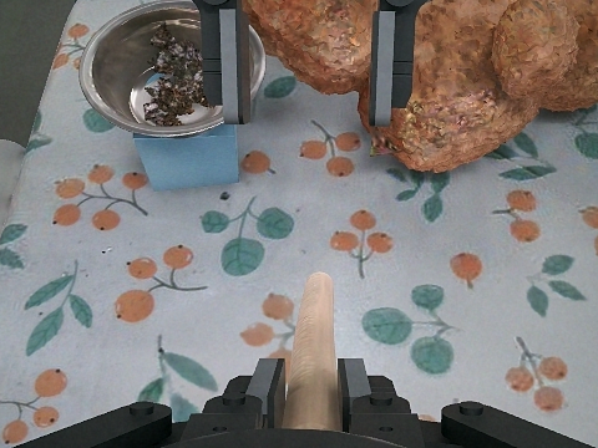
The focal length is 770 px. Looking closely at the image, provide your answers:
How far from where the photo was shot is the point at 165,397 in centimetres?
55.0

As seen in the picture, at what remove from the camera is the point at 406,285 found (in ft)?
1.948

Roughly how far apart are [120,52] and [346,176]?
207mm

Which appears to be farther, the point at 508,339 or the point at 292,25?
the point at 508,339

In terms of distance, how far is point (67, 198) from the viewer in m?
0.643

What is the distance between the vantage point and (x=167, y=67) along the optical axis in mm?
615

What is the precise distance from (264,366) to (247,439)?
0.125m

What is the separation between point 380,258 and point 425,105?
12.4cm

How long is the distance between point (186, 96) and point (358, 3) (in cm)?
15.8

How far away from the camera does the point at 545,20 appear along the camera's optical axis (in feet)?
1.647

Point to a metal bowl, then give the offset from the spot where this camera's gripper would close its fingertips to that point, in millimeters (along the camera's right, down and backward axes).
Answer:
(107, 52), offset (-147, -176, -387)

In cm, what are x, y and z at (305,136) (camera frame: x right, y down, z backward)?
(0.6, -7.7, -67.5)

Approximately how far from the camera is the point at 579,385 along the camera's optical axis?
1.798ft

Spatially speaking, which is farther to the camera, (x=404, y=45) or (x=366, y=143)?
(x=366, y=143)

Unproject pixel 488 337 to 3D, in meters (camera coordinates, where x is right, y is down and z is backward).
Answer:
(0.141, 0.085, -0.569)

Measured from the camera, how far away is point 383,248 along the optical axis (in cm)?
61.2

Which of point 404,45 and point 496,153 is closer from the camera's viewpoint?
point 404,45

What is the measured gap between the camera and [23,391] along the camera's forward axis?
21.80 inches
